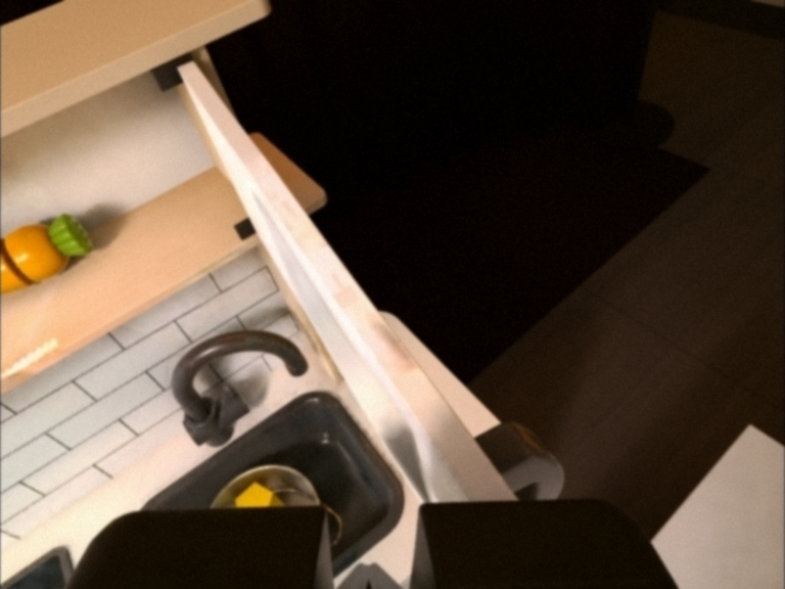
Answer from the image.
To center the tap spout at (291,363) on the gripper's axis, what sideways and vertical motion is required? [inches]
Shift 2.9 inches to the left and 5.5 inches down.
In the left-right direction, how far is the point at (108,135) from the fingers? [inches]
7.1 inches to the left.
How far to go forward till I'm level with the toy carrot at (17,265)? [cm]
It's 24.4 centimetres.
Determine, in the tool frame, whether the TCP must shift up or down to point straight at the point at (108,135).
In the end effector's frame, pointing straight at the point at (108,135) requires the gripper to move up.
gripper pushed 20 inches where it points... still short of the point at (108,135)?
no
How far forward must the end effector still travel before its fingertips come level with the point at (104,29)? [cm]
Estimated 23.1 centimetres.
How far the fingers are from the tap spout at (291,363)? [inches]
It's 15.3 inches.
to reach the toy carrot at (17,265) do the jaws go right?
no
